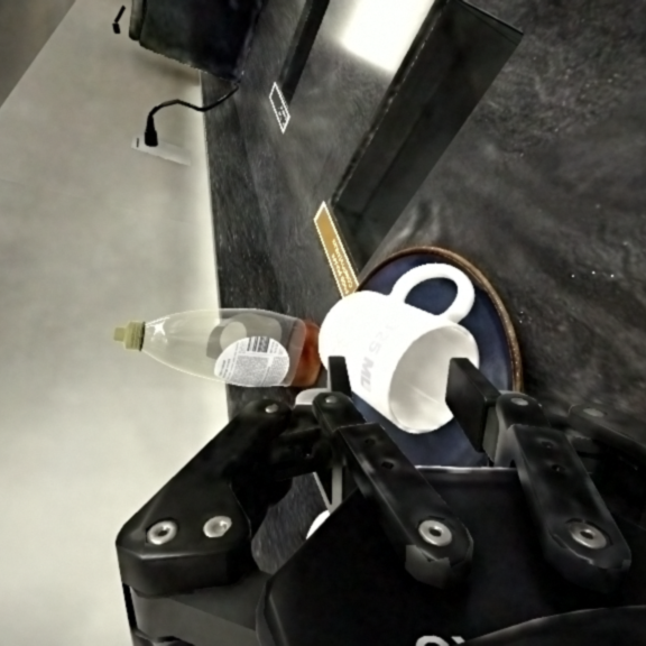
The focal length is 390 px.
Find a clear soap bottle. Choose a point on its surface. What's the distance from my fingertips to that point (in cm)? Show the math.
Where the fingertips would meet: pixel (394, 377), depth ≈ 16.6 cm
Clear soap bottle: pixel (269, 354), depth ≈ 44.8 cm
Ahead = object depth - fingertip depth = 44.8 - 16.6 = 28.2 cm
Right of the fingertips ≈ -8.4 cm
Down from the fingertips ≈ 1.4 cm
Straight-line distance = sqrt(ahead^2 + right^2 + down^2) = sqrt(28.2^2 + (-8.4)^2 + 1.4^2) = 29.5 cm
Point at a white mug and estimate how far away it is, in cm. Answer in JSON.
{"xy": [420, 343], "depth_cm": 32.4}
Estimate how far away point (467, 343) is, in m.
0.269
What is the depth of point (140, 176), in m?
0.713
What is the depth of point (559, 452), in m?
0.086
